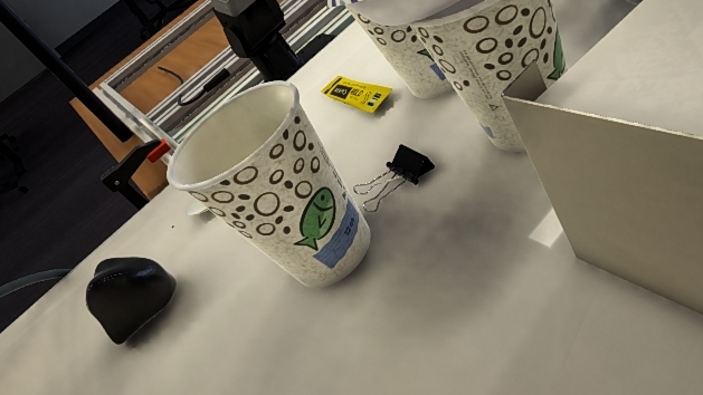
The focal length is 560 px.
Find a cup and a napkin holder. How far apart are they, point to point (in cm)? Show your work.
Cup: pixel (279, 188), depth ≈ 30.7 cm
Napkin holder: pixel (678, 204), depth ≈ 19.5 cm
Difference across the image ≈ 15.8 cm
Depth difference = 30.7 - 19.5 = 11.2 cm
Distance = sqrt(difference across the image^2 + depth difference^2) = sqrt(15.8^2 + 11.2^2) = 19.4 cm
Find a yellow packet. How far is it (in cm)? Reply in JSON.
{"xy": [344, 87], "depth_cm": 54.2}
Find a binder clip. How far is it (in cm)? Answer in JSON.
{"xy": [419, 163], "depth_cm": 39.2}
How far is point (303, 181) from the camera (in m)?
0.315
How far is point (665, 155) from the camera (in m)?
0.182
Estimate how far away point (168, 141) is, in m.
0.935
